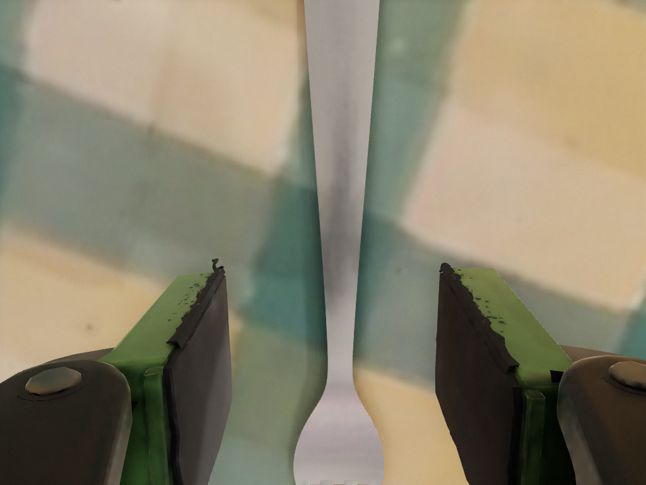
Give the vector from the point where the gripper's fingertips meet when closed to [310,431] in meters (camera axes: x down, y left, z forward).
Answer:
(0.031, 0.005, 0.036)

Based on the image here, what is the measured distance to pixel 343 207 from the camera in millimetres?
114

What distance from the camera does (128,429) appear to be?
4.7 cm

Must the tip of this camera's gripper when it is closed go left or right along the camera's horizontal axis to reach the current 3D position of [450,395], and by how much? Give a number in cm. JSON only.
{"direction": "right", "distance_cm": 1.7}

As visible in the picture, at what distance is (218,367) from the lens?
0.082 metres

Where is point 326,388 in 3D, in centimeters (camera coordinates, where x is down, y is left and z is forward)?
(3.3, -0.1, 12.4)

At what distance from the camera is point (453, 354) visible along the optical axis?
8.0 centimetres

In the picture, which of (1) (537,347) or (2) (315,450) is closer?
(1) (537,347)

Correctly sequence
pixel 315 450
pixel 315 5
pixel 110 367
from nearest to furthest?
pixel 110 367 < pixel 315 5 < pixel 315 450

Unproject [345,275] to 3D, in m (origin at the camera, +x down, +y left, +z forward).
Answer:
(0.007, -0.005, 0.117)

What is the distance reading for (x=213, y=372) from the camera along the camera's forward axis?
0.254ft

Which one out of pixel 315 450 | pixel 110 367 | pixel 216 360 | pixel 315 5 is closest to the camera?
pixel 110 367

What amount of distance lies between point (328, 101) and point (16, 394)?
81 mm

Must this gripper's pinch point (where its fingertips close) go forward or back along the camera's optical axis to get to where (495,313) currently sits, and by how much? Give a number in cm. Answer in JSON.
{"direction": "back", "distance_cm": 2.3}

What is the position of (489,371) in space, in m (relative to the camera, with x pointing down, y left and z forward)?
(0.015, -0.019, 0.062)

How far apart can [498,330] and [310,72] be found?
6.6 cm

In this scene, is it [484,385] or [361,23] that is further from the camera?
[361,23]

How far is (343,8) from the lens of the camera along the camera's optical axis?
0.106m

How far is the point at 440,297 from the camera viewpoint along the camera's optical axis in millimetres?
89

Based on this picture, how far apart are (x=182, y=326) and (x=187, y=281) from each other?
0.084ft

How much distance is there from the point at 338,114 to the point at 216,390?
2.33 inches

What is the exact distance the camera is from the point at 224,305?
0.089 metres

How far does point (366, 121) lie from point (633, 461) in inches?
3.33

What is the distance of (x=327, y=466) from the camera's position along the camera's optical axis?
0.134m

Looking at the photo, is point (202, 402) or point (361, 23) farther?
point (361, 23)

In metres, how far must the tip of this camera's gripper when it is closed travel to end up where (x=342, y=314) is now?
0.025
